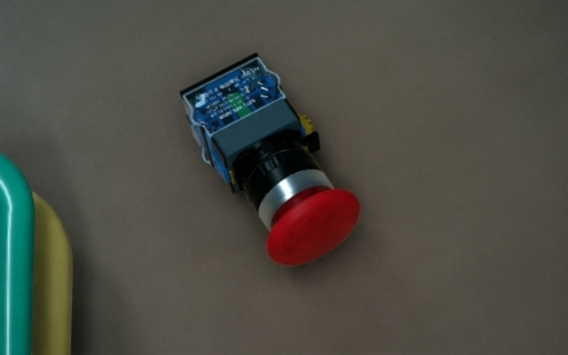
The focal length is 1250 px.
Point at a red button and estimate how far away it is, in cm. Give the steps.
Pixel: (256, 151)
Edge pixels: (212, 74), (331, 250)
Size in the image = √((331 - 212)² + (250 - 74)²) = 212 px
Physical size ≈ 8.3 cm
Distance from the camera = focal length · physical size / size in the image = 1250 · 8.3 / 212 = 48.9 cm
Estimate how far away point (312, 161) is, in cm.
47.0
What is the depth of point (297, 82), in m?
0.52
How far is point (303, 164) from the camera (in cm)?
46.5
